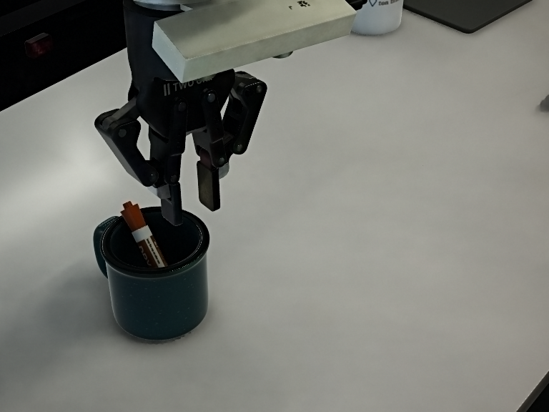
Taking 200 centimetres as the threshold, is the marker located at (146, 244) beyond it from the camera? no
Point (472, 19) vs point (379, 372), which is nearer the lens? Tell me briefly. Of point (472, 19) and point (379, 372), the lower depth value goes to point (379, 372).
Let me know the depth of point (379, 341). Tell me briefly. In camera coordinates, point (379, 341) has a depth of 92.2 centimetres.
